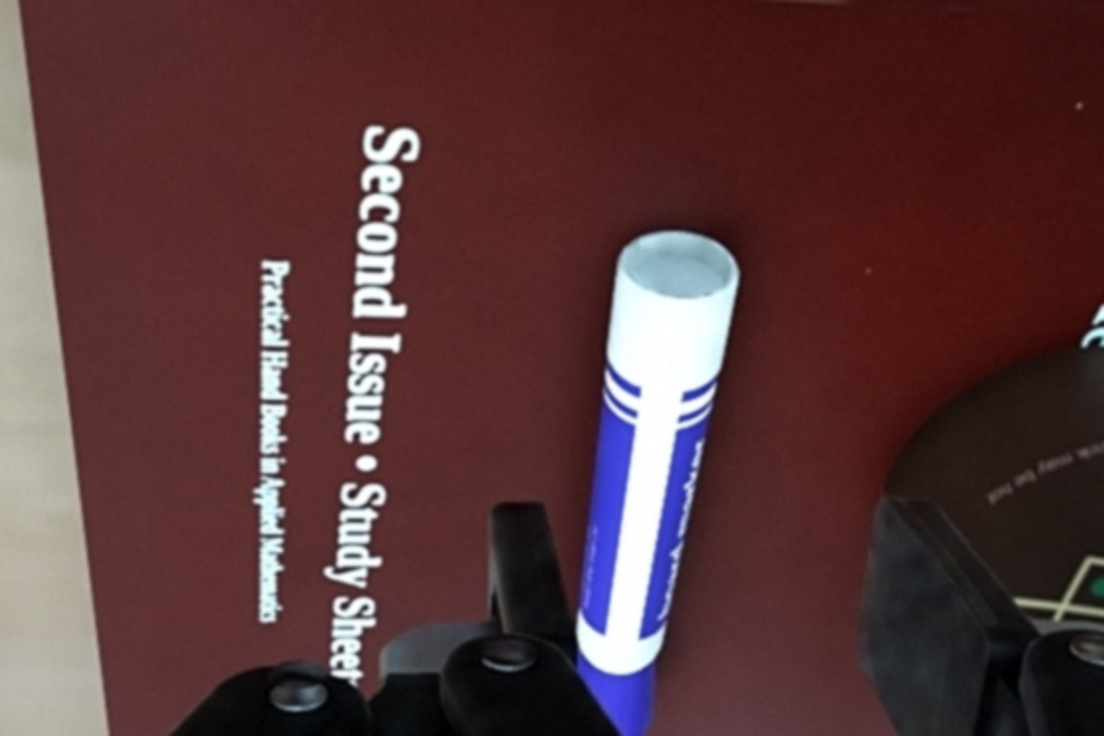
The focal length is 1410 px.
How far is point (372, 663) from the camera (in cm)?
29.5
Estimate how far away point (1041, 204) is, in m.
0.225
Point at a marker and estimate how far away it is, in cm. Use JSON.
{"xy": [620, 598], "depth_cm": 26.1}
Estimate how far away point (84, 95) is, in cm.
19.7
